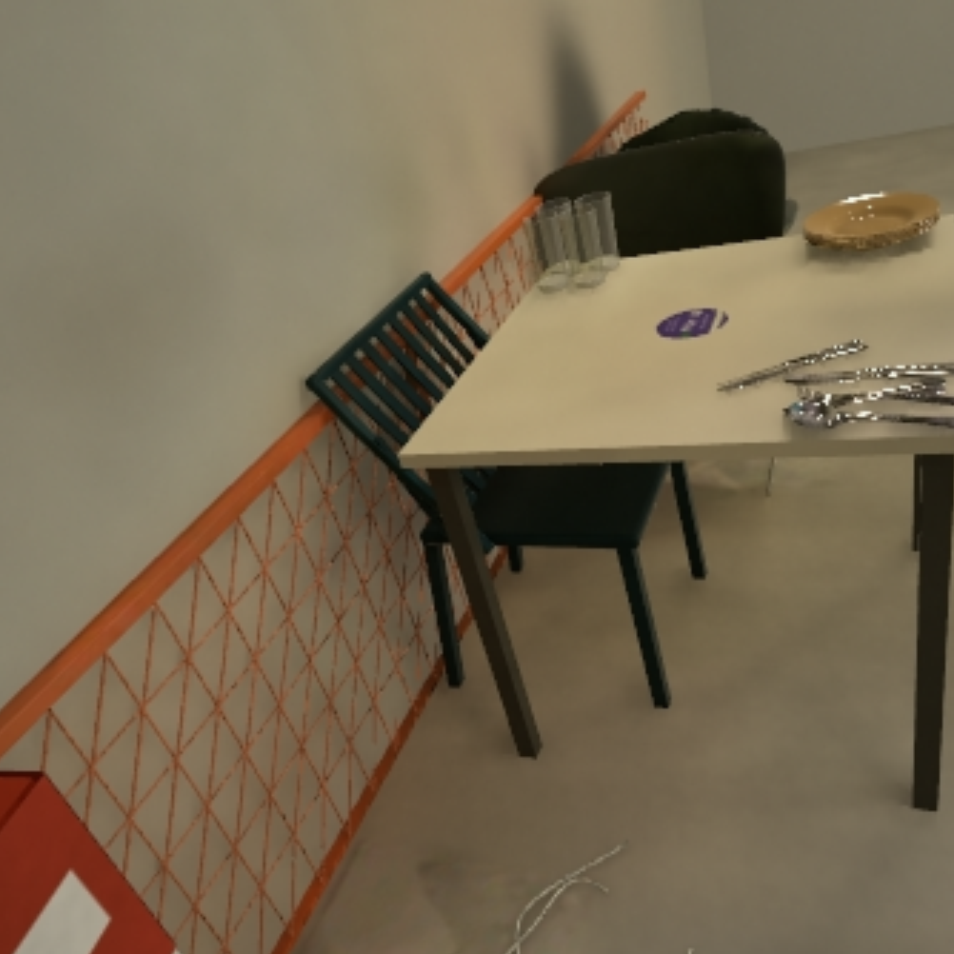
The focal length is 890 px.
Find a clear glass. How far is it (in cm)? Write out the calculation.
Location: (546, 264)
Edge pixels: (538, 211), (557, 291)
Apparent size = sqrt((557 - 538)**2 + (291 - 211)**2) = 82 px
Real size ~ 16.5 cm
Distance = focal length * real size / apparent size = 890 * 16.5 / 82 = 179.1 cm
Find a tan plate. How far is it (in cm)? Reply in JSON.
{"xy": [864, 221], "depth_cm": 164.8}
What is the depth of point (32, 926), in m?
0.602
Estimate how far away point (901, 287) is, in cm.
143.2
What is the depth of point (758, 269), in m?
1.648
